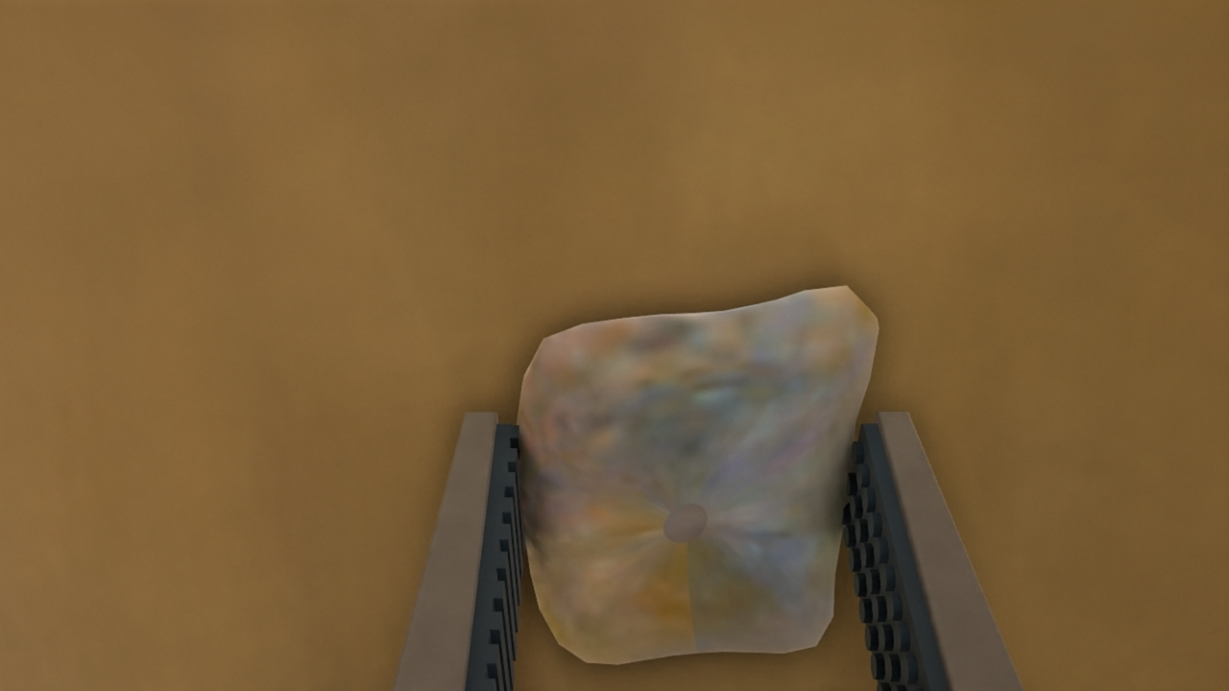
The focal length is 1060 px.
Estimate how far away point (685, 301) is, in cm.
15.5
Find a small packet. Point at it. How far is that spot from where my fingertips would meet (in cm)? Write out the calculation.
Where the fingertips would meet: pixel (683, 462), depth ≈ 14.8 cm
Small packet: pixel (681, 433), depth ≈ 13.2 cm
Ahead = object depth − fingertip depth = 13.2 − 14.8 = -1.6 cm
Right of the fingertips ≈ -0.1 cm
Down from the fingertips ≈ -0.5 cm
Total distance = √(ahead² + right² + down²) = √((-1.6)² + (-0.1)² + (-0.5)²) = 1.7 cm
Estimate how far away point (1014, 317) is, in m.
0.156
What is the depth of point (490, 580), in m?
0.121
